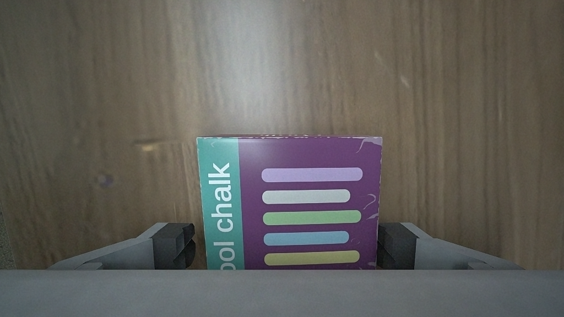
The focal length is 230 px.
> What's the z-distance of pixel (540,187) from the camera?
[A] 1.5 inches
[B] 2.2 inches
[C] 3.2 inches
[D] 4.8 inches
D
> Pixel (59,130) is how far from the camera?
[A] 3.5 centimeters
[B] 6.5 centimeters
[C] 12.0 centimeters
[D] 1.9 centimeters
C
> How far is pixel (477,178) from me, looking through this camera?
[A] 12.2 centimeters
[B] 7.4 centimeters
A
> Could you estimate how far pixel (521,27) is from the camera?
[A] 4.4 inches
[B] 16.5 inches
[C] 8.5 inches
A
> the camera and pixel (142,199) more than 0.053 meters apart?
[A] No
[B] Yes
B
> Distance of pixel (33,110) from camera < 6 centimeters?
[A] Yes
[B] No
B
